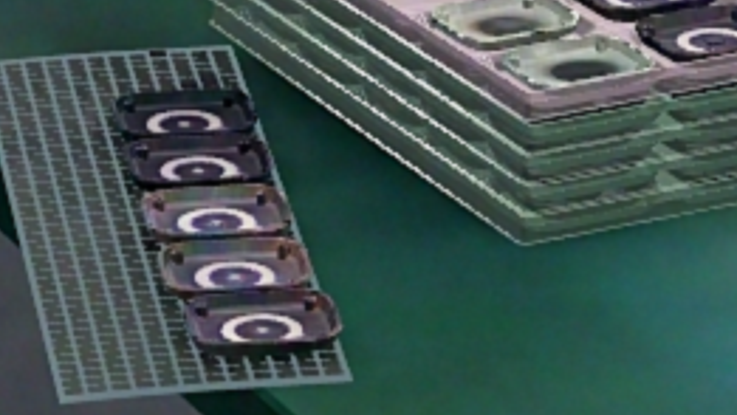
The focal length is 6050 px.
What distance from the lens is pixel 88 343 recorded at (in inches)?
68.28

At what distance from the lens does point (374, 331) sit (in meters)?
1.75

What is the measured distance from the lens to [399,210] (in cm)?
183.3

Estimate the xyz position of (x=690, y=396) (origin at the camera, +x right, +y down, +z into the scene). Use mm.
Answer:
(91, 53, 1701)

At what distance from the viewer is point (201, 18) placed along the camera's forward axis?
199.3 cm

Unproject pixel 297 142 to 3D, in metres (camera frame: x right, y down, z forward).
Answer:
(-0.022, -0.020, 1.887)

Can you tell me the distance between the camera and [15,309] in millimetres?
3646

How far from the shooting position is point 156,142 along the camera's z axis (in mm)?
1863

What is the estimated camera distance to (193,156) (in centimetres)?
186.2

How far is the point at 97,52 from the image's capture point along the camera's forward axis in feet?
6.44

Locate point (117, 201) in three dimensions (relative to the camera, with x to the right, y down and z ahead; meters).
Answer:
(-0.076, -0.002, 1.835)

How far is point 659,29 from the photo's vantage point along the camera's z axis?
6.075ft
